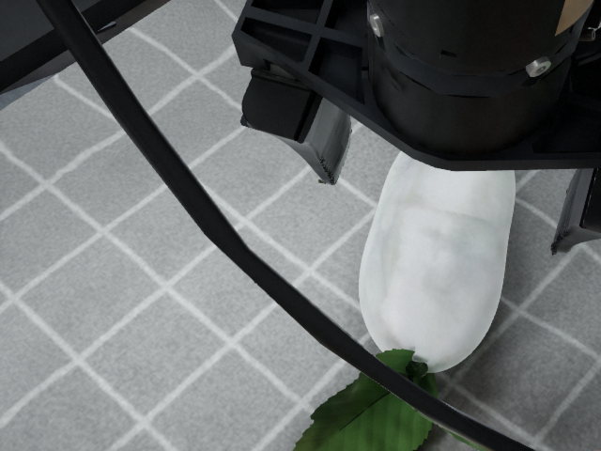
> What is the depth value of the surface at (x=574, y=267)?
421 mm, roughly.
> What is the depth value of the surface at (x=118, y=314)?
393 mm, roughly.
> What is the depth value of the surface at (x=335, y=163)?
360 mm, roughly.
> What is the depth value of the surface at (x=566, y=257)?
423 mm, roughly.
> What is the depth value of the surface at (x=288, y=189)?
437 mm, roughly.
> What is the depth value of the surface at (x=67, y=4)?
114 mm, roughly.
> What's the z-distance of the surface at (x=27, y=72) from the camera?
Close to 484 mm.
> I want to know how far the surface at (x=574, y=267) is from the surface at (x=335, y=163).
Estimated: 131 mm.
